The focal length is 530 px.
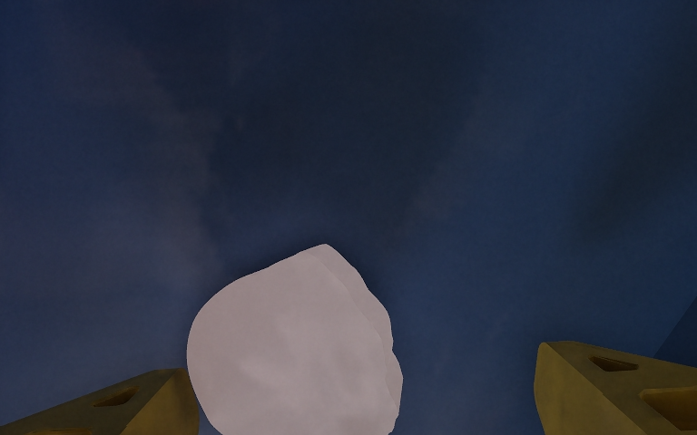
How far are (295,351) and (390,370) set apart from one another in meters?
0.015

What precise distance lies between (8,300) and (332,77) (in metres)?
0.071

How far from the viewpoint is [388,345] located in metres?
0.079

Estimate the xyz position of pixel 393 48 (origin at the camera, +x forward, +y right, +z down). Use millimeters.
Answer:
(77, 7, -25)

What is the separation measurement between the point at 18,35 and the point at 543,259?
9.1cm

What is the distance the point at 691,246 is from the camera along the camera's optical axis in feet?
0.319

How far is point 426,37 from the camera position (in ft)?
0.251

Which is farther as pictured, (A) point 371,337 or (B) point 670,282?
(B) point 670,282

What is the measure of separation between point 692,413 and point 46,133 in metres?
0.101

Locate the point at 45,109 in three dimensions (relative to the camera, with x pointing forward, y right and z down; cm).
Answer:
(7.9, -4.5, -1.6)

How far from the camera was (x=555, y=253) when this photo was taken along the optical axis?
9.6cm

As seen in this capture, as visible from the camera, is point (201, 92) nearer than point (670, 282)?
Yes

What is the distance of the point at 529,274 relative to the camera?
0.323 feet

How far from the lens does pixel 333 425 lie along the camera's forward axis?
0.084 m

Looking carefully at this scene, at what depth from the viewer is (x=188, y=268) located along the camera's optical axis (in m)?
0.094

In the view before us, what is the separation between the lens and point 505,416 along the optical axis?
4.63 inches

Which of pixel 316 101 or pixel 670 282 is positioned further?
pixel 670 282
